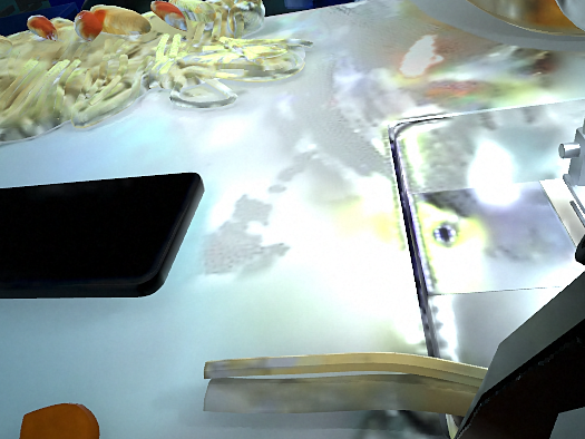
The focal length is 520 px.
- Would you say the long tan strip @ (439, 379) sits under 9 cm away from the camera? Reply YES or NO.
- NO
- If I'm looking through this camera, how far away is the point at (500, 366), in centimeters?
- 8.0 cm
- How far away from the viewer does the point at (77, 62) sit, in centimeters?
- 38.1 cm
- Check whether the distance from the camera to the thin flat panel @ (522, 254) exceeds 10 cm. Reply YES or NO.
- YES
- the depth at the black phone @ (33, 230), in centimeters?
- 23.4 cm
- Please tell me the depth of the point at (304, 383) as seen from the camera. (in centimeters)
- 16.2 cm
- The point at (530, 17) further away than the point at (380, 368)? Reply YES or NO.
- YES
